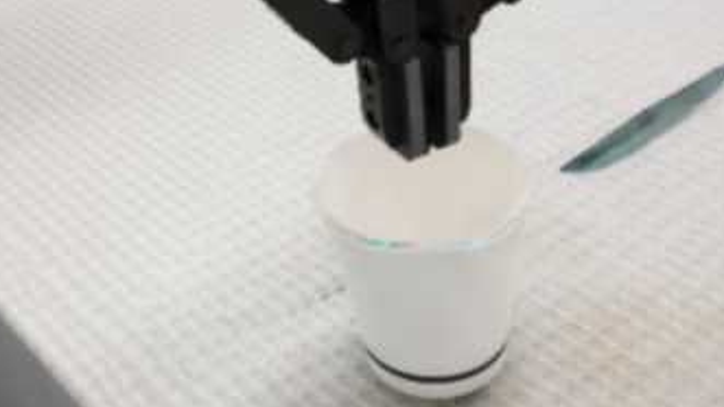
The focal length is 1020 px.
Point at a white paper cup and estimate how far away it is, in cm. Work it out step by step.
Location: (414, 272)
Edges: (330, 236), (515, 273)
Size in pixels = √((515 - 330)² + (273 - 236)²) = 189 px
Physical size ≈ 6.3 cm
Distance = focal length · physical size / size in pixels = 1020 · 6.3 / 189 = 34.0 cm
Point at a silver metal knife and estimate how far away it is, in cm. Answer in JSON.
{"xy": [620, 145], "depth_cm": 47.5}
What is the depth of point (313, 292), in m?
0.421
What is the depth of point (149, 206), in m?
0.484
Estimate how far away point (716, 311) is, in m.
0.384
